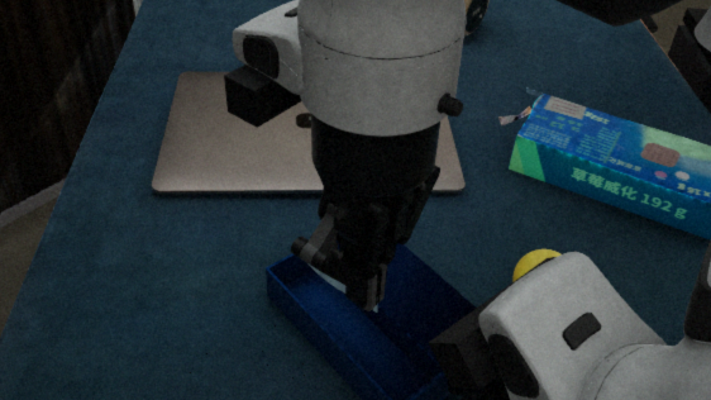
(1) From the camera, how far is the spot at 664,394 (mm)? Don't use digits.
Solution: Two hundred eighty-four millimetres.
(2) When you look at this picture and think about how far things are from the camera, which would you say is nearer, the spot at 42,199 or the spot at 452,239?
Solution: The spot at 452,239.
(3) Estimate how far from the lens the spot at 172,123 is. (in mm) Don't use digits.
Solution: Seven hundred sixty-four millimetres.
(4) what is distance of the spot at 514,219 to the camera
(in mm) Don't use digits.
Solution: Six hundred eighty-eight millimetres.
